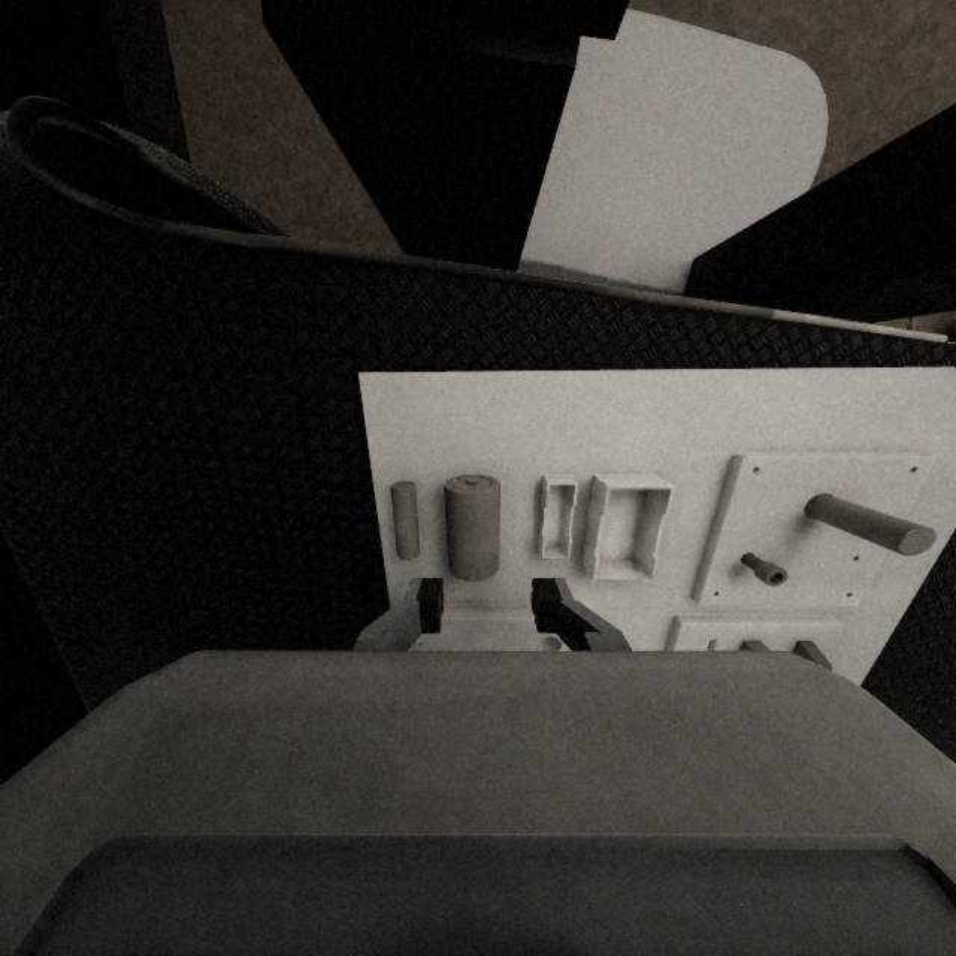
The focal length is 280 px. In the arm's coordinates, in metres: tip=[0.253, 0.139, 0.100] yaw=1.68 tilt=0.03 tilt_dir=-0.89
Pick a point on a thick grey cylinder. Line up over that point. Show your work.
Thick grey cylinder: pixel (468, 556)
Where the gripper would land: (487, 554)
Offset right in the picture ≈ -0.011 m
Offset up in the picture ≈ 0.001 m
Picture right, in the arm's axes = (cos(yaw), sin(yaw)) = (cos(1.68), sin(1.68)) = (-0.109, 0.994)
Picture up, in the arm's axes = (-sin(yaw), cos(yaw)) = (-0.994, -0.109)
Move = offset right × picture right + offset up × picture up = -0.011 × (-0.109, 0.994) + 0.001 × (-0.994, -0.109) = (0.000, -0.011) m
New position = tip + move = (0.253, 0.139) + (0.000, -0.011) = (0.253, 0.128) m
Distance to move = √(0.000² + (-0.011)²) = 0.011 m
Already lined up (within 0.02 m)? 0.011 < 0.02, so yes
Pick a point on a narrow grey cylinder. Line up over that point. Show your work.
Narrow grey cylinder: pixel (402, 498)
Where the gripper would land: (487, 554)
Offset right in the picture ≈ -0.051 m
Offset up in the picture ≈ 0.030 m
Picture right, in the arm's axes = (cos(yaw), sin(yaw)) = (cos(1.68), sin(1.68)) = (-0.109, 0.994)
Picture up, in the arm's axes = (-sin(yaw), cos(yaw)) = (-0.994, -0.109)
Move = offset right × picture right + offset up × picture up = -0.051 × (-0.109, 0.994) + 0.030 × (-0.994, -0.109) = (-0.024, -0.054) m
New position = tip + move = (0.253, 0.139) + (-0.024, -0.054) = (0.229, 0.085) m
Distance to move = √((-0.024)² + (-0.054)²) = 0.059 m
Already lined up (within 0.02 m)? 0.059 ≥ 0.02, so no
